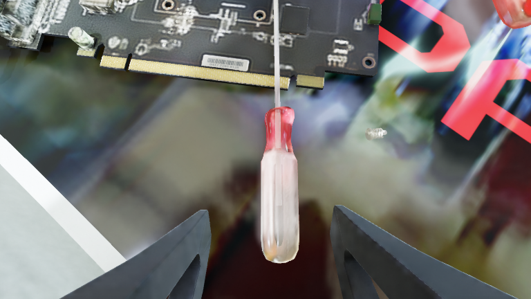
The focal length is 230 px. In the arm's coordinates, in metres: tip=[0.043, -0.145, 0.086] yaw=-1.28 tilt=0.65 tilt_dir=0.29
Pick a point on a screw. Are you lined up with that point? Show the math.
Screw: at (378, 133)
Spot straight below the gripper: (269, 220)
Error right in the image ≈ 0.045 m
Error up in the image ≈ 0.036 m
Image right, in the arm's axes = (cos(yaw), sin(yaw)) = (cos(-1.28), sin(-1.28)) = (0.287, -0.958)
Image up, in the arm's axes = (-sin(yaw), cos(yaw)) = (0.958, 0.287)
Move = error right × image right + error up × image up = 0.045 × (0.287, -0.958) + 0.036 × (0.958, 0.287) = (0.047, -0.033) m
Goal = tip + move = (0.043, -0.145) + (0.047, -0.033) = (0.090, -0.178) m
Distance to move = √(0.047² + (-0.033)²) = 0.057 m
Lined up (within 0.02 m)? 0.057 ≥ 0.02, so no
